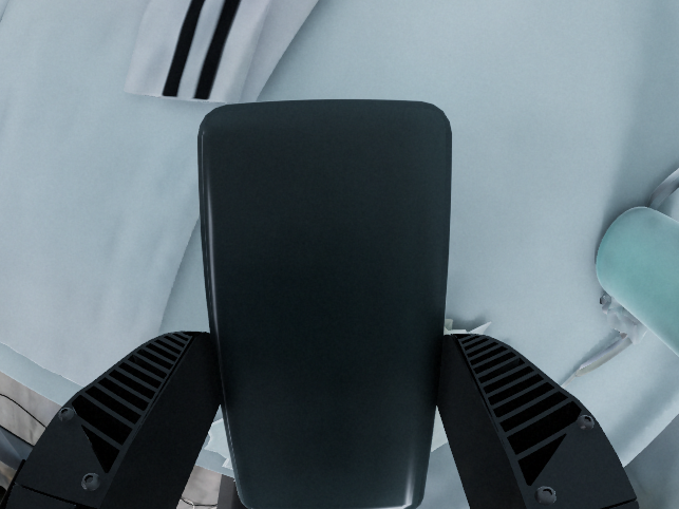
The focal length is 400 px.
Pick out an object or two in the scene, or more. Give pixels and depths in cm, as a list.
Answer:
- water bottle [664, 280]: 18.9 cm
- black rounded slab [359, 258]: 9.6 cm

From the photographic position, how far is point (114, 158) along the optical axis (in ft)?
0.631

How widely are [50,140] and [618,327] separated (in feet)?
1.406

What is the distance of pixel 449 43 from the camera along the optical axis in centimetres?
19.7

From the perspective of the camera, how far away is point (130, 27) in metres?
0.165

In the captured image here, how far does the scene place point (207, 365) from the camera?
0.102 metres

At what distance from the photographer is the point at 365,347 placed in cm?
10.1

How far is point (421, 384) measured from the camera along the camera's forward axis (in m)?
0.103

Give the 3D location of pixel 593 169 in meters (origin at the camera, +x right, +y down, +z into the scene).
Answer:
(0.175, -0.062, 0.232)

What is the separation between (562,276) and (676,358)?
244mm

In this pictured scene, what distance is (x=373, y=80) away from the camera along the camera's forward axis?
0.205 m

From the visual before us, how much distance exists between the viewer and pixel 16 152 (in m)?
0.181

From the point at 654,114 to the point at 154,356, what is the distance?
331 mm

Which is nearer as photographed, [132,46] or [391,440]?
[391,440]

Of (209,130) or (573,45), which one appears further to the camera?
(573,45)

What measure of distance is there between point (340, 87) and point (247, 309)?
5.97 inches

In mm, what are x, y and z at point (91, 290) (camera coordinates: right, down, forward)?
(-163, 21, 225)
